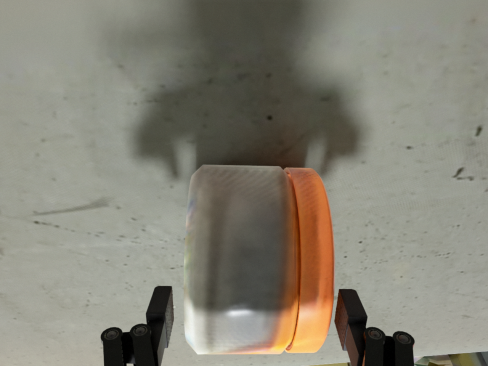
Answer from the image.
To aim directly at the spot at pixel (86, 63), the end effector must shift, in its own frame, up.
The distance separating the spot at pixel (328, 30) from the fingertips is 0.125 metres.
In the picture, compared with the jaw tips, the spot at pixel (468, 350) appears lower.
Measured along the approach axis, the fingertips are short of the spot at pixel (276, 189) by 0.021 metres.
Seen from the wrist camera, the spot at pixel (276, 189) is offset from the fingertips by 0.009 metres right.
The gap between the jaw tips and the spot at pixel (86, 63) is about 0.133 metres.
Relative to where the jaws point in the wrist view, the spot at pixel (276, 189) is 0.046 metres up.
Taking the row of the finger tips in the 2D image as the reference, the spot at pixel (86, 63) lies above it.
